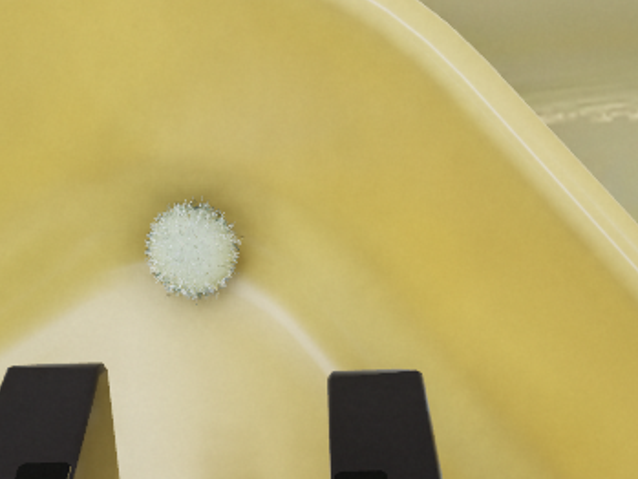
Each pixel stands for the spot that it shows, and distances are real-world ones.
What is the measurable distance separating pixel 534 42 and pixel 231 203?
0.191ft

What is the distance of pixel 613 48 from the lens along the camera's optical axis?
0.225 meters

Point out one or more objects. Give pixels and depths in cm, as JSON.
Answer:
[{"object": "pale green pom pom", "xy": [178, 247], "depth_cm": 20.0}]

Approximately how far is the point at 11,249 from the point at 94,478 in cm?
9.9

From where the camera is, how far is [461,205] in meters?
0.166

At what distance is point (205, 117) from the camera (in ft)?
0.625

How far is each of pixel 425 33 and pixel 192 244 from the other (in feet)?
0.199

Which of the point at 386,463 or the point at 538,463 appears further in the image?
the point at 538,463

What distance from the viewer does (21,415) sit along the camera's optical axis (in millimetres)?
110

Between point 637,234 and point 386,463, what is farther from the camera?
point 637,234

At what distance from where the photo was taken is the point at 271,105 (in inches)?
7.18

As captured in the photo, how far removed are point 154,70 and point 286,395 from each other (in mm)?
55

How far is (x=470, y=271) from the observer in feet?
0.576

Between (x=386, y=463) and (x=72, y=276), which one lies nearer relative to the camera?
(x=386, y=463)

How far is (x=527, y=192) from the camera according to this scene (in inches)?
5.94

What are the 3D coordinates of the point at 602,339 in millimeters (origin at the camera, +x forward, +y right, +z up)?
(157, 32, -11)

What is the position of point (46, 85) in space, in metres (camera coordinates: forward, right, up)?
(0.179, -0.035, 0.020)

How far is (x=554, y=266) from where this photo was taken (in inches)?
6.14
